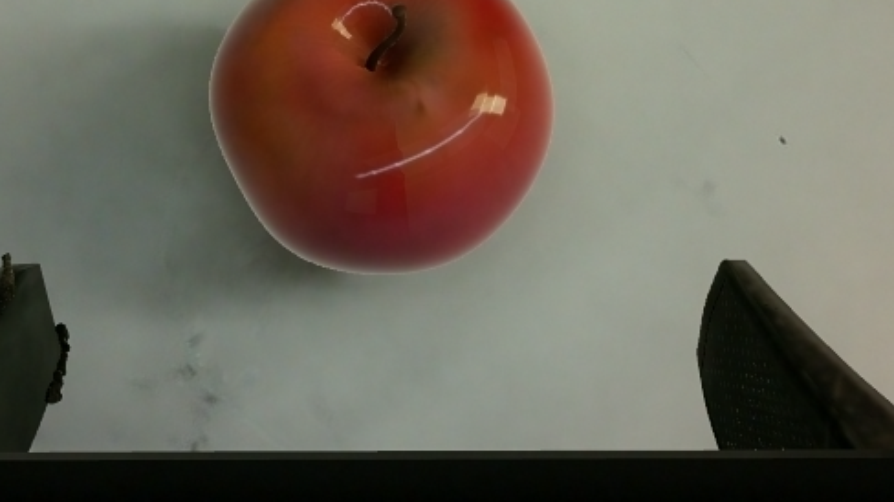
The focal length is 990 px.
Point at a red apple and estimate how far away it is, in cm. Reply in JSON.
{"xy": [370, 65], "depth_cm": 21.0}
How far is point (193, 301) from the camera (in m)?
0.258
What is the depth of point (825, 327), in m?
0.255
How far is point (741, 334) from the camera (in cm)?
13.8
